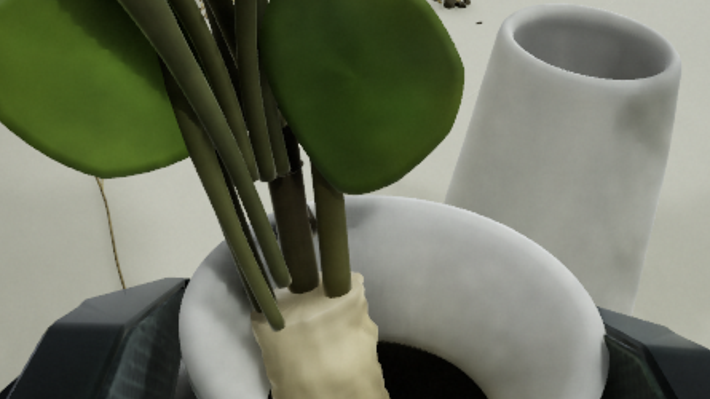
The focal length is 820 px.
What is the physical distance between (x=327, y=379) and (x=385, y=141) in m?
0.029

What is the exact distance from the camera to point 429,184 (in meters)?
0.424

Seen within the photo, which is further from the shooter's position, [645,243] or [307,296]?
[645,243]

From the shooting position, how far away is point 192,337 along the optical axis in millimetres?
84

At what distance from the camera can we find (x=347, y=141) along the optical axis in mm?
87

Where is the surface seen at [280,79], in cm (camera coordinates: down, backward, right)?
(-1.2, -8.2, -0.7)

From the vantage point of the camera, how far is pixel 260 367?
0.095 meters

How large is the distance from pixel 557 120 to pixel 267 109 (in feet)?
0.542

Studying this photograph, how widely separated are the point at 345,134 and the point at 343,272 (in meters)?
0.017

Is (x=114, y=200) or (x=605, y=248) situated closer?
(x=605, y=248)

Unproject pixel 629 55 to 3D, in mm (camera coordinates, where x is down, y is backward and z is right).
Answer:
(-47, -269, 90)

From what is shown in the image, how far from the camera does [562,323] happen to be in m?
0.093

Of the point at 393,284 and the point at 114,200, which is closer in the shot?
the point at 393,284

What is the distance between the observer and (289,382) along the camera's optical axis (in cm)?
9.5

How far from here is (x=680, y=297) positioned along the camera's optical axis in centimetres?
36.8

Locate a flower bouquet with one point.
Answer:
[394,91]

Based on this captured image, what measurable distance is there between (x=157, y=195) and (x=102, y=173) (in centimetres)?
32.8

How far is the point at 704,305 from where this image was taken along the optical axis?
1.199 feet
